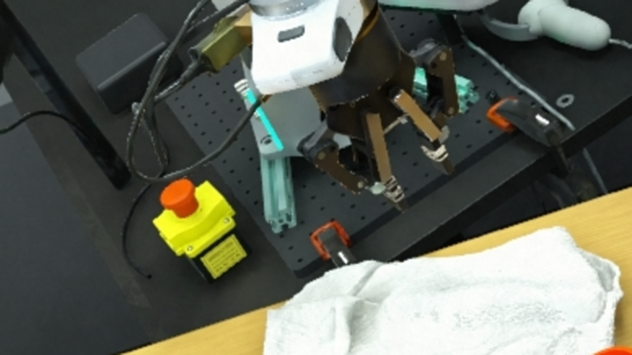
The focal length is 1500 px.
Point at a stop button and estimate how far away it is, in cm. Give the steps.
Position in the image: (202, 219)
Edge pixels: (166, 187), (235, 267)
Size in pixels = √((235 - 166)² + (267 - 187)²) = 106 px
Real size ≈ 11.0 cm
Depth = focal length × real size / size in pixels = 1500 × 11.0 / 106 = 155.7 cm
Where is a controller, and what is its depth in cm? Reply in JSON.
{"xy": [539, 13], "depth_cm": 156.1}
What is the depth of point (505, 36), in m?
1.587
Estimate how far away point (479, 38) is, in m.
1.640
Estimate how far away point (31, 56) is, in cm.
165.7
